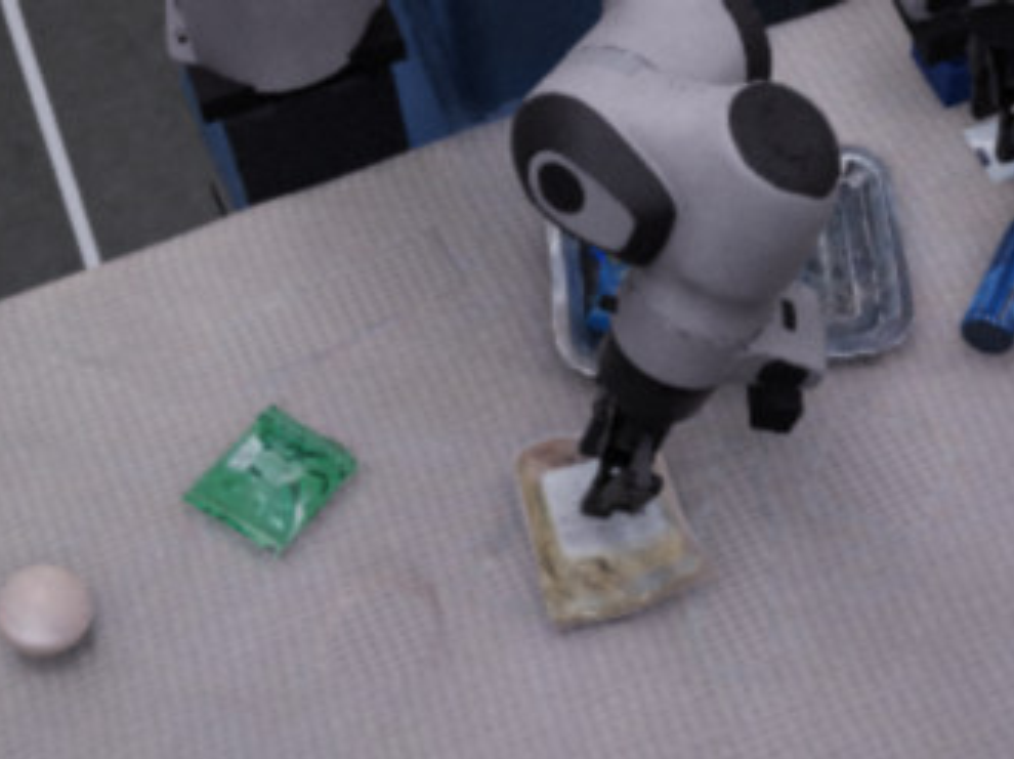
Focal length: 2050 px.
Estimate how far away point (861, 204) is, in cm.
153.1
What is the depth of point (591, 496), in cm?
133.7
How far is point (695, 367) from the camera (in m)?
1.19
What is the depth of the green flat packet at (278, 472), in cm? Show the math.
True size ≈ 9.3 cm
Edge pixels: (230, 525), (316, 433)
Size in the image = √((316 - 230)² + (525 - 433)²) = 126 px
Depth = focal length · true size / size in the image = 2050 · 9.3 / 126 = 151.3 cm
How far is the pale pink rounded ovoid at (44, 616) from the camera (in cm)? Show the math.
True size ≈ 6.1 cm
Edge pixels: (44, 565), (44, 654)
Size in the image = 654 - 565 = 89 px
Depth = focal length · true size / size in the image = 2050 · 6.1 / 89 = 140.5 cm
